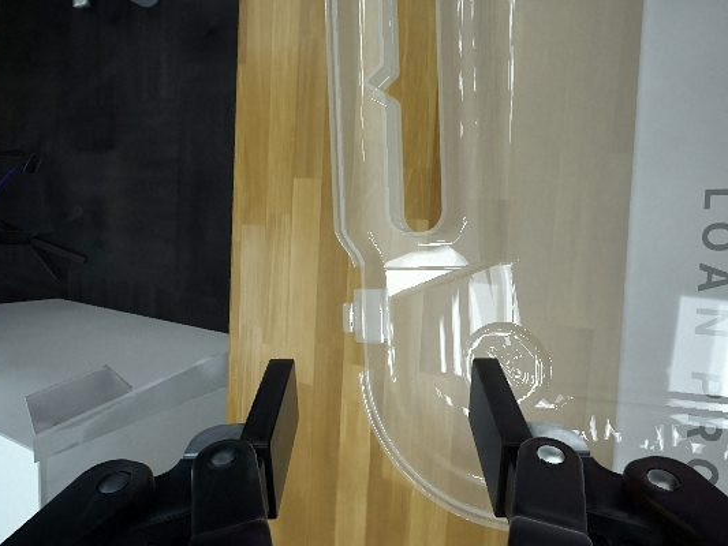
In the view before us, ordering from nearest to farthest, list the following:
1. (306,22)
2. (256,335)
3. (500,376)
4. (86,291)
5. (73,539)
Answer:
(73,539), (500,376), (306,22), (256,335), (86,291)

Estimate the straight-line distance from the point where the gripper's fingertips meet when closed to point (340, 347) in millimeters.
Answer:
225

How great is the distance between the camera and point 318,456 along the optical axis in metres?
0.38

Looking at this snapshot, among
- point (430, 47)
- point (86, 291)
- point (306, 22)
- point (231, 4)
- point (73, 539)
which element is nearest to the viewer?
point (73, 539)

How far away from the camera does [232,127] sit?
1.40 meters

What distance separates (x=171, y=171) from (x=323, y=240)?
53.32 inches

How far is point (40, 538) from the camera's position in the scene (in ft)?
0.25

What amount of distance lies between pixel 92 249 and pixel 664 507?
6.616 ft

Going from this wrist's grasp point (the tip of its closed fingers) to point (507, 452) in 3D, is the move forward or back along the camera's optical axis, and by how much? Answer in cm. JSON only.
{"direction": "back", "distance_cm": 4.1}

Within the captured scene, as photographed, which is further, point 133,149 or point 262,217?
point 133,149

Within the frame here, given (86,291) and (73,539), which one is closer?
(73,539)

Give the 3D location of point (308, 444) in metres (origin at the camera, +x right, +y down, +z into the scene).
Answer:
(-0.045, 0.138, 0.385)

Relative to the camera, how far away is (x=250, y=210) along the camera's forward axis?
403 mm

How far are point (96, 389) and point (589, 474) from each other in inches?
33.85

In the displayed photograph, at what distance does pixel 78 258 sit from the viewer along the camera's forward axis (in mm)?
1781

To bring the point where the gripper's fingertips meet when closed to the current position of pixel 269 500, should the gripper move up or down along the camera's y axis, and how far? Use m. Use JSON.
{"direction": "down", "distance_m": 0.018}

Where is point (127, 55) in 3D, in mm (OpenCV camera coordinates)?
(-795, -733, 1628)

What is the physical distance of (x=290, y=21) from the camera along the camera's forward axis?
0.37 m

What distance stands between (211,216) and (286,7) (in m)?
1.17

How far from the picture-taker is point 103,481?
0.290 feet

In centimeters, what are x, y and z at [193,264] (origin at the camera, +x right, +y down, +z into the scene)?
(-53.9, -2.8, 152.1)

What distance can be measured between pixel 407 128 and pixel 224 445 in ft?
0.89

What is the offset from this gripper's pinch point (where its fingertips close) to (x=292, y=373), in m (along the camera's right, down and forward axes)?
(-0.026, -0.004, -0.009)

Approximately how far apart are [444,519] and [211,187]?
4.333 ft

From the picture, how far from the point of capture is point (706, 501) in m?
0.08

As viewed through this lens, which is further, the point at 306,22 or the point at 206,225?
the point at 206,225

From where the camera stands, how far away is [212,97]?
1439mm
